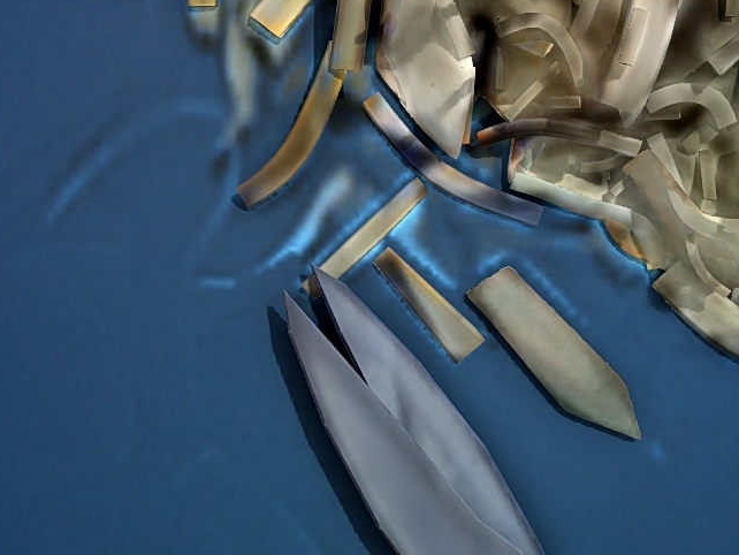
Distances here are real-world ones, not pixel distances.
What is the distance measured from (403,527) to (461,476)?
18mm

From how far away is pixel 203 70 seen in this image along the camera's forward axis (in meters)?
0.205

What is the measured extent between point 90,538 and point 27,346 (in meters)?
0.048

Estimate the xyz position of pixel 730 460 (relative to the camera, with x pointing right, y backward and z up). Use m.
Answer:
(0.086, -0.205, -0.044)

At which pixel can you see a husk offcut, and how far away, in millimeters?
(545, 351), 200 millimeters

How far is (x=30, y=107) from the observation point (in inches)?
7.83

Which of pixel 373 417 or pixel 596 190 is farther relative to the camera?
pixel 596 190

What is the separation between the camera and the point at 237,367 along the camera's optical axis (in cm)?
19.6

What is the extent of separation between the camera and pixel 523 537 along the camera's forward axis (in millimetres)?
191

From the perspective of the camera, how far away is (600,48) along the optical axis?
0.618 ft

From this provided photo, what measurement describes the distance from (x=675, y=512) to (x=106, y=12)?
0.602 feet

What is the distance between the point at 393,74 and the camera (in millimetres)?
208

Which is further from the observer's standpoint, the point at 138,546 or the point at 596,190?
the point at 596,190

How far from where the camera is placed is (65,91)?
200 millimetres

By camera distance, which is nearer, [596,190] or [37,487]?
[37,487]

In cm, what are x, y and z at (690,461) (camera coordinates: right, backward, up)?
(7.6, -20.4, -4.4)

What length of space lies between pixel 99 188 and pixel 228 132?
0.112 feet

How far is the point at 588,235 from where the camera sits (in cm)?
20.9

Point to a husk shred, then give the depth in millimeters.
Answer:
(502, 207), 205 millimeters
